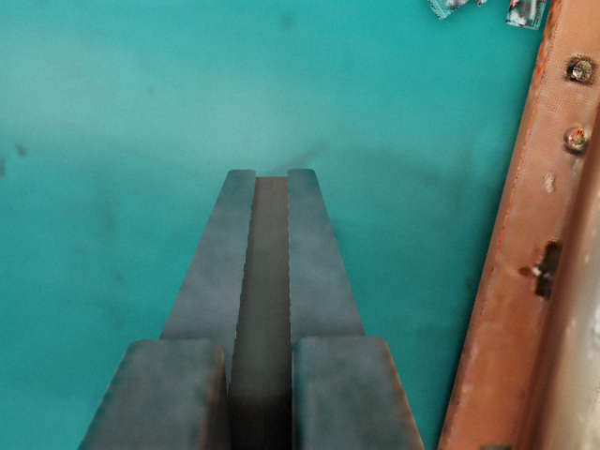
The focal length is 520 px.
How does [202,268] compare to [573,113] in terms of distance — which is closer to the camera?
[202,268]

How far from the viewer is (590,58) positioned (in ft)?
0.441

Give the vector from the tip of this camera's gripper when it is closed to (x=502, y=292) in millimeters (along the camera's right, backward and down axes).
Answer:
(62, -60, 20)

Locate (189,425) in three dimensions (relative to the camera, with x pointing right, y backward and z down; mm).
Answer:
(-7, -31, 12)

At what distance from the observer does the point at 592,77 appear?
13.5cm

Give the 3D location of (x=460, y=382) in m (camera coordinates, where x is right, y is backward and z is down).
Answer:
(0.048, -0.155, 0.047)

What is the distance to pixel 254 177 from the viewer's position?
0.081 metres

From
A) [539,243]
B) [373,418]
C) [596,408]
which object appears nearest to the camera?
[373,418]

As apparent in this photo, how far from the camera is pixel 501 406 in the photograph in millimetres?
156

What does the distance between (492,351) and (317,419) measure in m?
0.135

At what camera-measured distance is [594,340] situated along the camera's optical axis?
127mm

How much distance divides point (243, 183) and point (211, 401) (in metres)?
0.049

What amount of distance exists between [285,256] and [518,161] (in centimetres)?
10.2

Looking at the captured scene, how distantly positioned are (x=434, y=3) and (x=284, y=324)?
0.370 ft

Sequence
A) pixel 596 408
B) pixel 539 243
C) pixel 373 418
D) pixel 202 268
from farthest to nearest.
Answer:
pixel 539 243 > pixel 596 408 > pixel 202 268 > pixel 373 418

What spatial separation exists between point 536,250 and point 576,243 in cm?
1.0

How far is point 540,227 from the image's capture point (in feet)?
0.473

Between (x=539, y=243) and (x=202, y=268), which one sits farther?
(x=539, y=243)

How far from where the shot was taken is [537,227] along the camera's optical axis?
0.144 metres

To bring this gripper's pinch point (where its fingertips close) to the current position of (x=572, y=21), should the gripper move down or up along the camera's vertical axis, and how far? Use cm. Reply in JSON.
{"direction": "up", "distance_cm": 5.1}

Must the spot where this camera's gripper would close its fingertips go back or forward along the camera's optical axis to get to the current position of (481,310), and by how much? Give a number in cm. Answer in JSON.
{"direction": "forward", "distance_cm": 6.1}

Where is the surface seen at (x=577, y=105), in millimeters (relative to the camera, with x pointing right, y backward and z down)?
(73, -137, -31)

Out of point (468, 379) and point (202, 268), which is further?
point (468, 379)

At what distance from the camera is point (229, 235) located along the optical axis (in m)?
0.064

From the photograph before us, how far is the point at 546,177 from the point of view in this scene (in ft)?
0.463

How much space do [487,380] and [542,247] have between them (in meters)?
0.042

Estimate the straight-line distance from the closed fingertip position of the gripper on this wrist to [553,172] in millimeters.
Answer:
91
